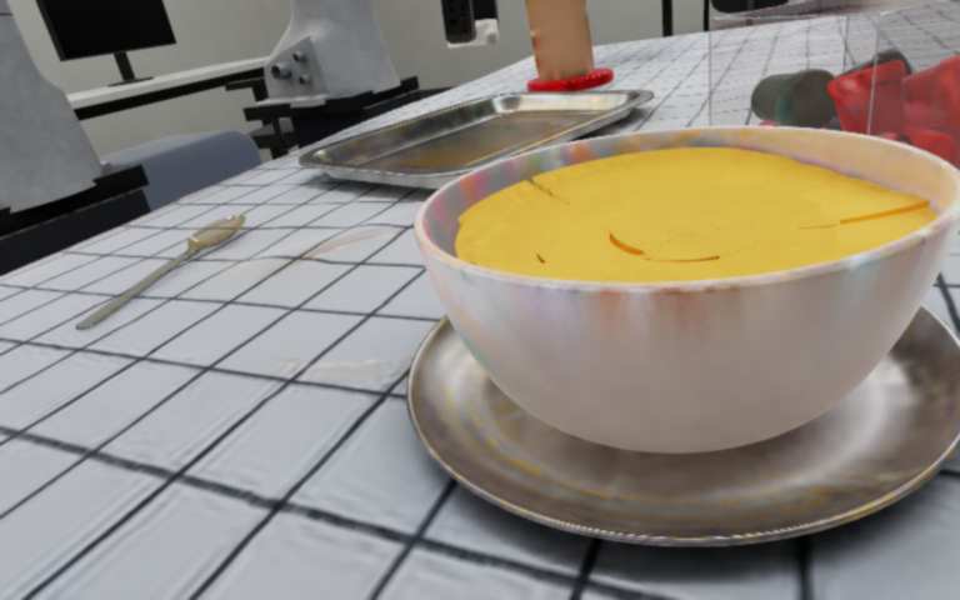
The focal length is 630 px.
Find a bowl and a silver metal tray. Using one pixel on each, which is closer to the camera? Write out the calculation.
Bowl: pixel (654, 375), depth ≈ 10.9 cm
Silver metal tray: pixel (406, 144), depth ≈ 54.6 cm
Comparison: 10.9 < 54.6
Closer to the camera: bowl
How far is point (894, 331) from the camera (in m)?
0.114
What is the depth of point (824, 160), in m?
0.169
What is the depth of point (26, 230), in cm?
49.5
